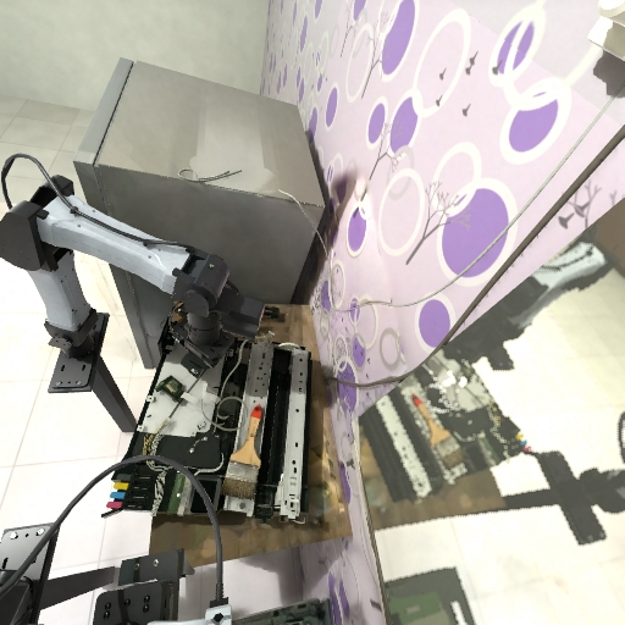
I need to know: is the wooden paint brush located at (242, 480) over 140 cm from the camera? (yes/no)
no
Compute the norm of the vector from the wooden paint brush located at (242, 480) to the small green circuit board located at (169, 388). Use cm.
That's roughly 24.3 cm.
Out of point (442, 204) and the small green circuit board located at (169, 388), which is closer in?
It's point (442, 204).
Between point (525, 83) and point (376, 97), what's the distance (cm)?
About 36.4 cm, straight-line.
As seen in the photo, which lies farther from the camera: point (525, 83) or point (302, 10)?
Point (302, 10) is further away.
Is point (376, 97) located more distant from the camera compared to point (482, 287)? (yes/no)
yes
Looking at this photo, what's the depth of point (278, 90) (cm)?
Depth: 165.5 cm.
